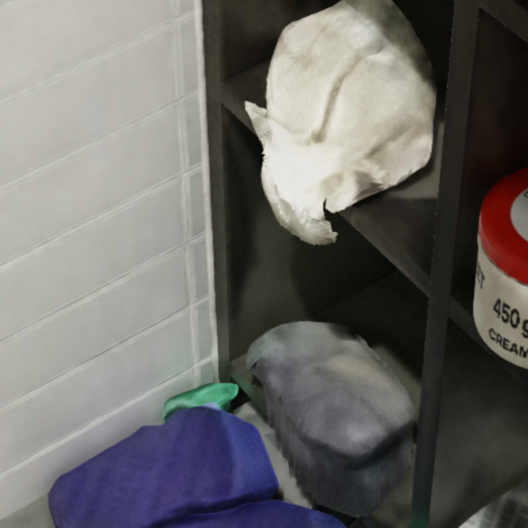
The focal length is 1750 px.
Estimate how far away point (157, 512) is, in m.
1.397
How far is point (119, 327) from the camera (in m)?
1.382
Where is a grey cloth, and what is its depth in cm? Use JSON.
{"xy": [360, 441], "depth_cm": 128.1}
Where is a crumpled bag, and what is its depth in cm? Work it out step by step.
Location: (343, 82)
Opposite edges: (263, 154), (435, 77)
Span in the image = sqrt((435 - 263)^2 + (154 - 77)^2) = 188 px
Physical span ≈ 12.6 cm
Distance from the camera = focal length * physical span / span in the image = 1750 * 12.6 / 188 = 117.3 cm
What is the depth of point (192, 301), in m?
1.421
